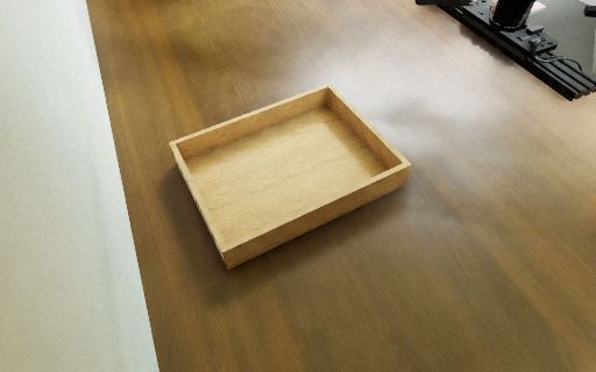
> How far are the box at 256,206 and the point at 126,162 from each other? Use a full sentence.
The box at 256,206 and the point at 126,162 sit about 23.7 cm from each other.
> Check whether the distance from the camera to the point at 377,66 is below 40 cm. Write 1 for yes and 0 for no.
0
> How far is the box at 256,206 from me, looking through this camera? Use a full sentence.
The distance from the camera to the box at 256,206 is 58.1 cm.
